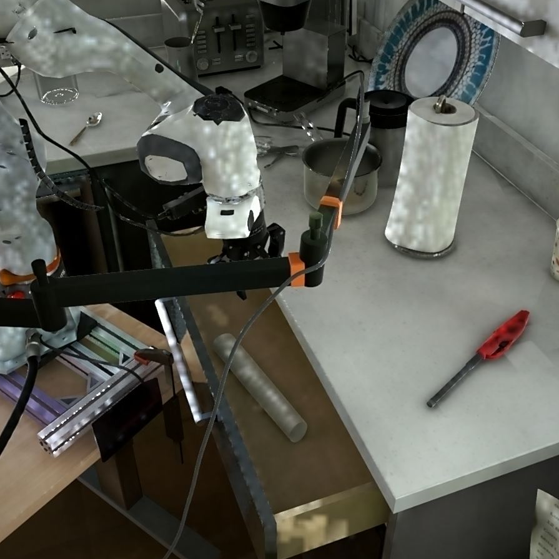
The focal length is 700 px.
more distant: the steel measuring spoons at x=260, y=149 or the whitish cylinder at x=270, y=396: the steel measuring spoons
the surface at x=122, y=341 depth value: 1.41m
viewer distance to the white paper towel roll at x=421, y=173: 1.29m
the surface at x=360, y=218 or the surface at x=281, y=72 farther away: the surface at x=281, y=72
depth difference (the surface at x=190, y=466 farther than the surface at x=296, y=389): 0.75m
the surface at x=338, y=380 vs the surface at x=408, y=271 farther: the surface at x=408, y=271
